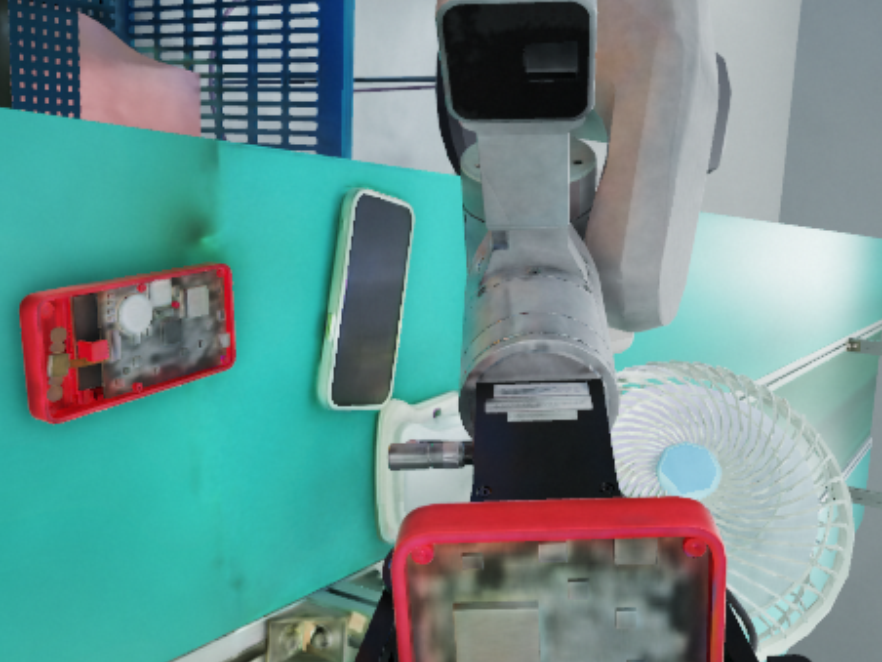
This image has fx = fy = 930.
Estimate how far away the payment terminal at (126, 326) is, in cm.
49.1
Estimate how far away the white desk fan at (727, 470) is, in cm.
61.2
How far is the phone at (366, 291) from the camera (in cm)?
64.8
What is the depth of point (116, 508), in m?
0.497
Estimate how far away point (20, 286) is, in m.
0.435
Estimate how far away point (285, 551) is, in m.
0.623
